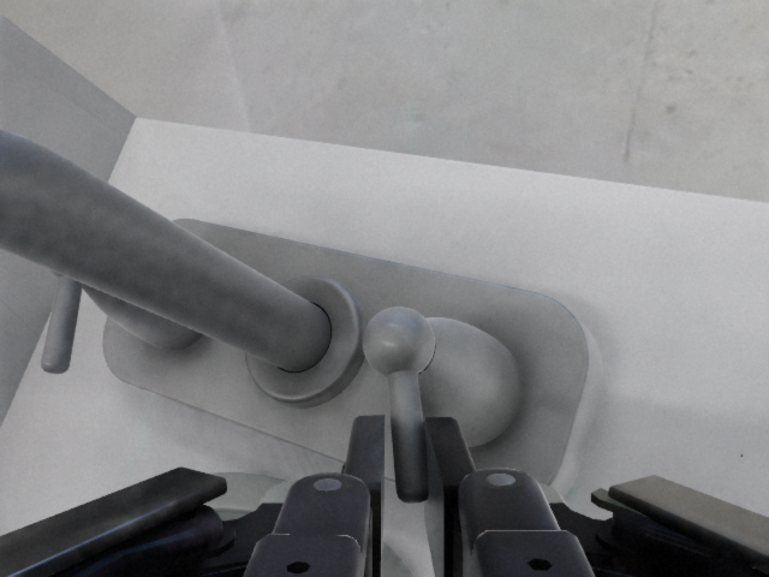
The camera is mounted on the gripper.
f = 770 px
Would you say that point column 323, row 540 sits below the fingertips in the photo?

Yes

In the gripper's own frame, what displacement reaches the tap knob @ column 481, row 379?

Right by 17 mm, then up by 14 mm, then forward by 18 mm

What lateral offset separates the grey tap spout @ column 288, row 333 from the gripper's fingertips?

Left by 28 mm

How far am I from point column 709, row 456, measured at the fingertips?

78 mm

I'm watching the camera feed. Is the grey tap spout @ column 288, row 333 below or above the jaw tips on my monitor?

Above

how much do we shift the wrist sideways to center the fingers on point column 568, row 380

Right by 41 mm

